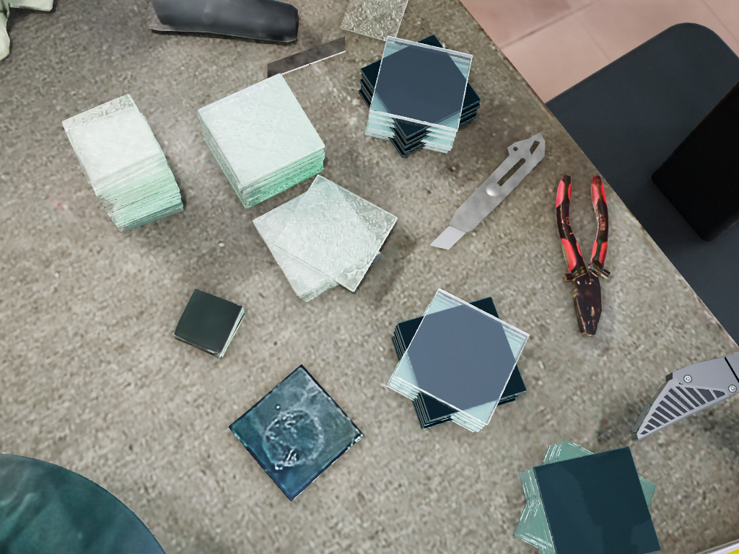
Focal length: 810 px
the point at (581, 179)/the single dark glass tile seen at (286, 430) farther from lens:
the point at (581, 179)
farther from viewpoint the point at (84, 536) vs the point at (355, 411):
the point at (355, 411)
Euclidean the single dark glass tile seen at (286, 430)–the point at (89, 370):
0.195 metres
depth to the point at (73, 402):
0.751 metres
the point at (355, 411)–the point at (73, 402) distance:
0.263 metres
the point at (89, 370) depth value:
0.762 metres
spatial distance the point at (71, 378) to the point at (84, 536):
0.322 metres
